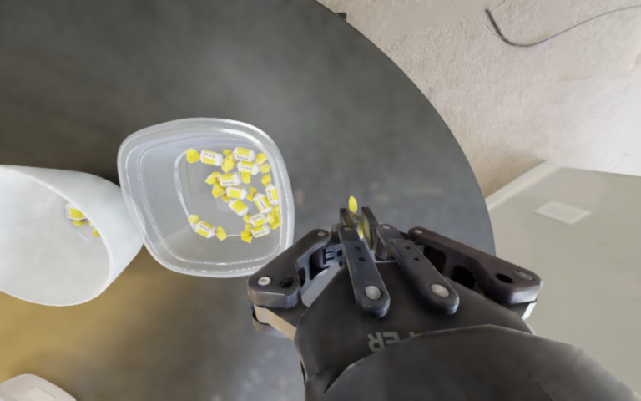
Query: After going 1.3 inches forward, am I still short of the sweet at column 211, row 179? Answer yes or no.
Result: Yes.
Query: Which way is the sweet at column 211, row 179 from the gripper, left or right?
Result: Left.
